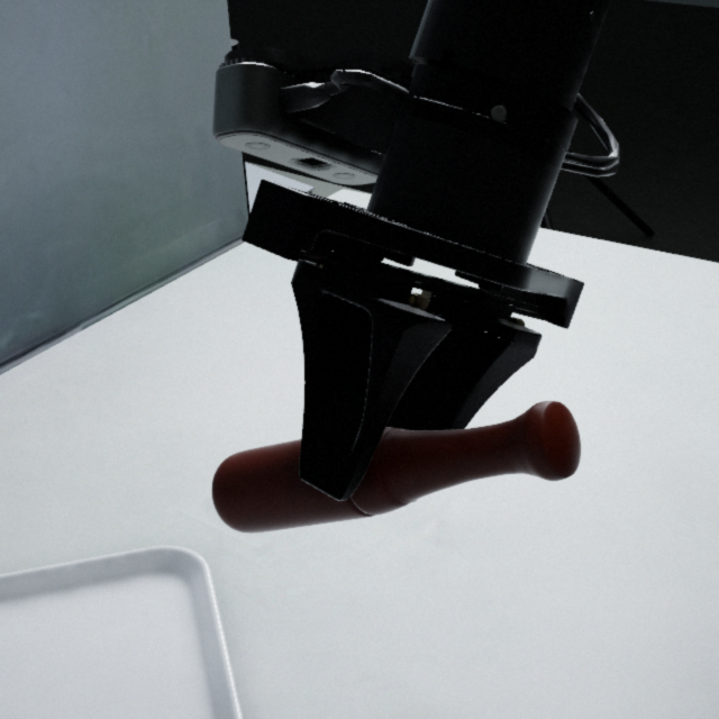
**I'm checking: the reddish-brown pestle near column 260, row 497 further than 200 mm from the camera? (Y/N)**
Y

**Which has more distance from the camera: the spot at column 112, row 557 or the spot at column 246, row 297?**
the spot at column 246, row 297

**Range to the spot at column 49, row 262?**
~1017 mm

**Find the depth of the spot at column 665, row 571.**
~603 mm

**Compare the depth of the spot at column 686, row 334 and the spot at column 572, row 82. Which is farther?**
the spot at column 686, row 334

**How far does the spot at column 429, row 647 lie from the point of view of this shot?**
~563 mm

